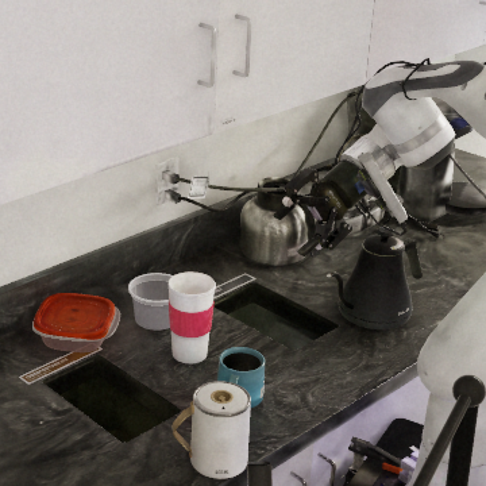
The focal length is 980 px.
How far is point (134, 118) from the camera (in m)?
1.578
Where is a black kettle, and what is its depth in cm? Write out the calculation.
Location: (375, 293)
Edges: (361, 246), (376, 329)
Size in the image = sqrt((376 - 361)^2 + (329 - 246)^2) = 84 px
Actual size ≈ 17.1 cm
Depth = focal length * actual size / size in the image = 980 * 17.1 / 84 = 199.5 cm
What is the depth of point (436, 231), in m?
2.366
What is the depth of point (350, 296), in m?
2.015
